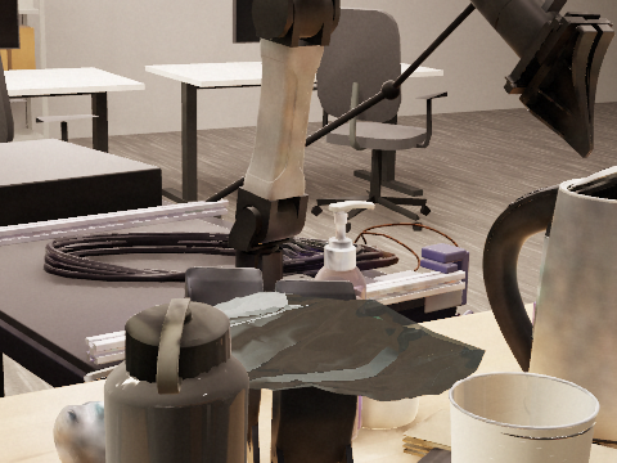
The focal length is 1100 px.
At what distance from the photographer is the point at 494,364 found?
1.177m

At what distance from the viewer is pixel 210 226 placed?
74.83 inches

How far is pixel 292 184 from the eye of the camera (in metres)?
1.389

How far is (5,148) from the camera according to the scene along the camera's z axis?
86.03 inches

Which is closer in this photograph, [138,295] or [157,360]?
[157,360]

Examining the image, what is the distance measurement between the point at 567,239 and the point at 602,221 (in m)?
0.039

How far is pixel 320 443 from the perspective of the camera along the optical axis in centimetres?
86.6

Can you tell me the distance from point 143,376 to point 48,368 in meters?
0.713

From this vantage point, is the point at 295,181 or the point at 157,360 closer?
the point at 157,360

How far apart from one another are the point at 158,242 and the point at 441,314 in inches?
17.54

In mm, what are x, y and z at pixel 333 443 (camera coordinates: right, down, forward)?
(20, 166, 869)

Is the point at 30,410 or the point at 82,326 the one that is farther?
the point at 82,326

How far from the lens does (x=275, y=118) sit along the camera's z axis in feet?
4.440

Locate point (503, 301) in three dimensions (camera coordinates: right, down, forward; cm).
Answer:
(19.5, 7.0, 110.3)

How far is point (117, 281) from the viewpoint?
5.047 feet

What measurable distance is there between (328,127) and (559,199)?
0.994m

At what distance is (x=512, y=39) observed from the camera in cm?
108.6

